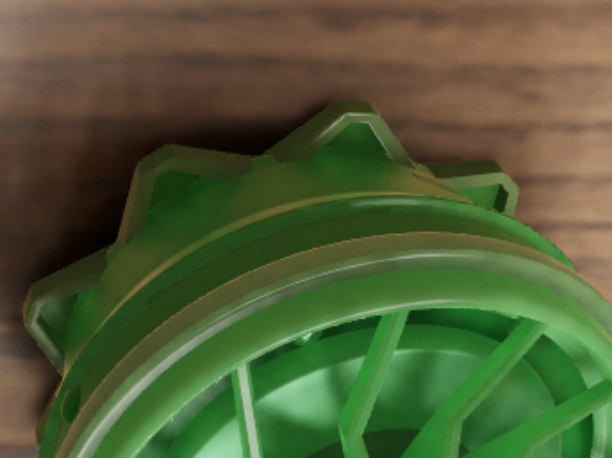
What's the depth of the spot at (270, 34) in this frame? The spot at (270, 34) sits 10.3 cm from the camera.
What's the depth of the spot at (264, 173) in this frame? The spot at (264, 173) sits 10.5 cm from the camera.
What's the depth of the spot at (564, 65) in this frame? The spot at (564, 65) sits 11.3 cm from the camera.
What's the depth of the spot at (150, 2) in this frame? The spot at (150, 2) sits 9.8 cm from the camera.
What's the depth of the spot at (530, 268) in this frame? The spot at (530, 268) sits 9.3 cm from the camera.
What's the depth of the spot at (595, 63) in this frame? The spot at (595, 63) sits 11.4 cm from the camera.
